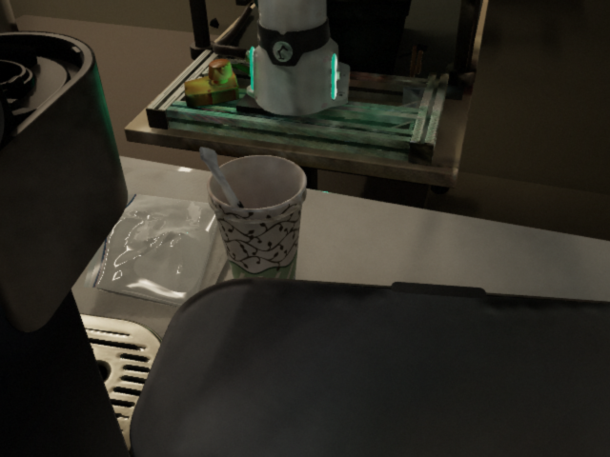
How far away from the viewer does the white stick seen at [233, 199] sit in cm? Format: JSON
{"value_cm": 49.1}
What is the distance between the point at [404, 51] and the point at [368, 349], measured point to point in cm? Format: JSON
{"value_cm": 119.3}
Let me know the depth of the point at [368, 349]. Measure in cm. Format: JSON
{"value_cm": 25.7}
